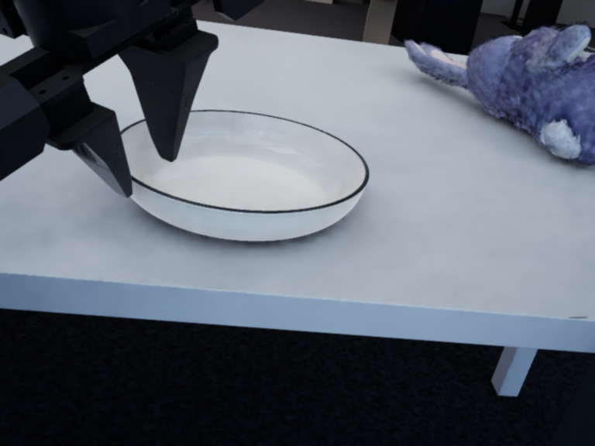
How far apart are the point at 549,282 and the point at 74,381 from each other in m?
1.102

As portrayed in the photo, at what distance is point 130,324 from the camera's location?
1404 millimetres

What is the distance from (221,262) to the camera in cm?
34.3

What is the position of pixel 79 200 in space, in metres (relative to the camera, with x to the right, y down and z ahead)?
(-0.146, -0.015, 0.385)

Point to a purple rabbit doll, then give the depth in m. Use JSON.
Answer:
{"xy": [524, 89], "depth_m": 0.609}

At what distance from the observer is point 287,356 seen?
4.522 ft

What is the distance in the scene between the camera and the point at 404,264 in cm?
36.9

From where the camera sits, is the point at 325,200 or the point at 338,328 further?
the point at 325,200

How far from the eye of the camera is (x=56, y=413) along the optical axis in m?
1.143

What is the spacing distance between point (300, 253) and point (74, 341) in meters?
1.123

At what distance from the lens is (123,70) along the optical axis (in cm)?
66.4

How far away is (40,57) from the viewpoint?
246 mm

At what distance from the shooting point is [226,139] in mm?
479

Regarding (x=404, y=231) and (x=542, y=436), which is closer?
(x=404, y=231)

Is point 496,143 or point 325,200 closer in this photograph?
point 325,200

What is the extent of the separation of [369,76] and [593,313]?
53.0 centimetres

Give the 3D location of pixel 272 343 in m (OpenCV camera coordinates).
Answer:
(-0.062, 0.297, 1.412)

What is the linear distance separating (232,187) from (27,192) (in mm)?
138
